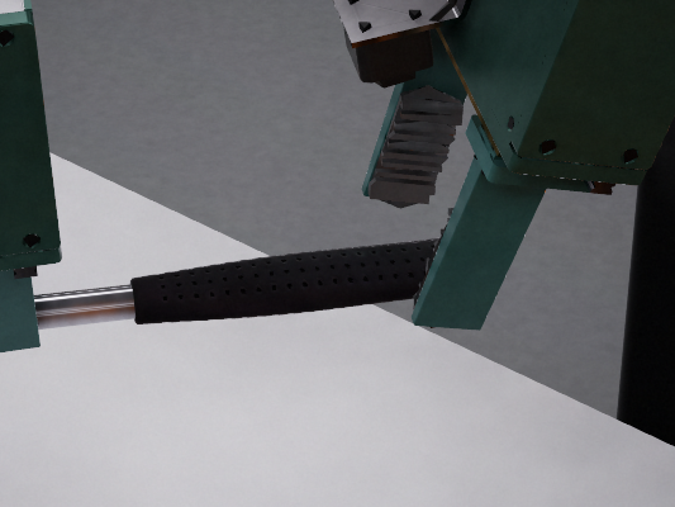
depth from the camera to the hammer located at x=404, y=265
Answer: 0.717 m.
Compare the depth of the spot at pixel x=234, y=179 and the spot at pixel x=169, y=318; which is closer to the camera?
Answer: The spot at pixel x=169, y=318.
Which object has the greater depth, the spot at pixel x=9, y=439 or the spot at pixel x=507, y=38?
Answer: The spot at pixel x=9, y=439.
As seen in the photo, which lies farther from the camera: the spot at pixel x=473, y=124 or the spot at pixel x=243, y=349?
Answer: The spot at pixel x=243, y=349.
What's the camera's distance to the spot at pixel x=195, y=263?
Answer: 1.032 m.
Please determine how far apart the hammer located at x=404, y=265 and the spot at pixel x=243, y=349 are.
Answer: 0.267 m.
